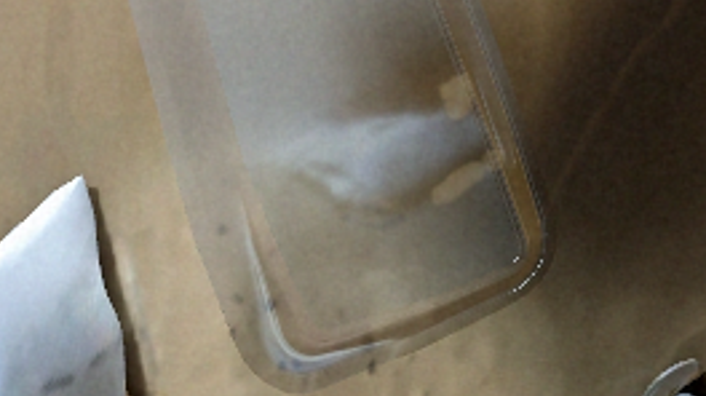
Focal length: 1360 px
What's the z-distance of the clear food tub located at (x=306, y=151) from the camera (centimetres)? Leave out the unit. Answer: 54.6
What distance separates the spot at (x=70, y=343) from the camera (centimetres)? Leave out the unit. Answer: 53.6
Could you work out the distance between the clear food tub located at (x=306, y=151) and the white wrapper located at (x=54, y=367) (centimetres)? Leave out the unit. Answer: 12.5
